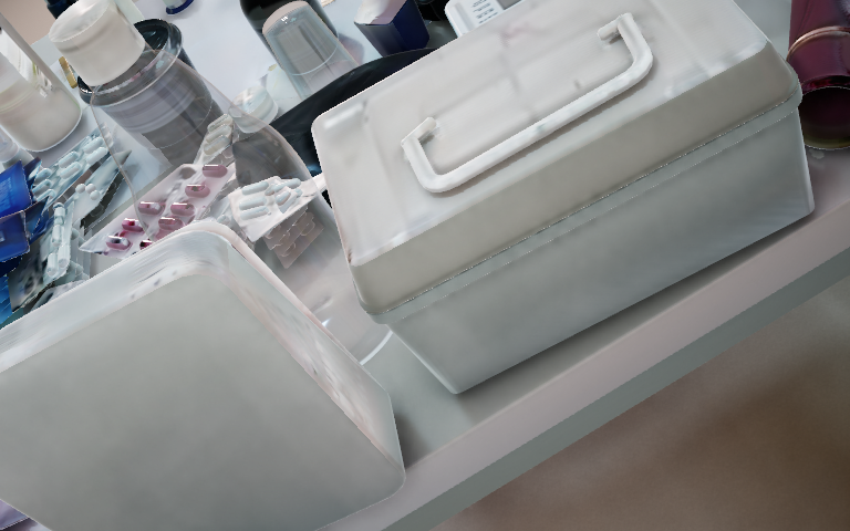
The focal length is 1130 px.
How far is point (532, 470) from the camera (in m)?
1.440
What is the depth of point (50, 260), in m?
0.770
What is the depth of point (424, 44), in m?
0.786
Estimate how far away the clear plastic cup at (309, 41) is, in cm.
77.8
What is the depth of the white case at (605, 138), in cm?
48.4
